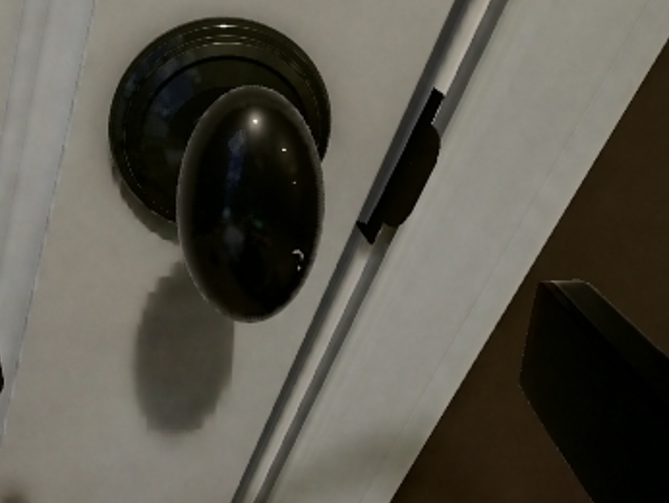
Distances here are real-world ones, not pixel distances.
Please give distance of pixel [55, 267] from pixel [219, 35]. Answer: about 9.4 cm
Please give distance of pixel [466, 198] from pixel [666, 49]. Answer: about 8.4 cm
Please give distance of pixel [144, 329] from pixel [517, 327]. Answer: about 15.5 cm
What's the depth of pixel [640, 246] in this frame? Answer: about 25.7 cm
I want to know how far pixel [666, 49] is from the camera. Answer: about 20.9 cm
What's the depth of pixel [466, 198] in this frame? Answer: about 20.7 cm
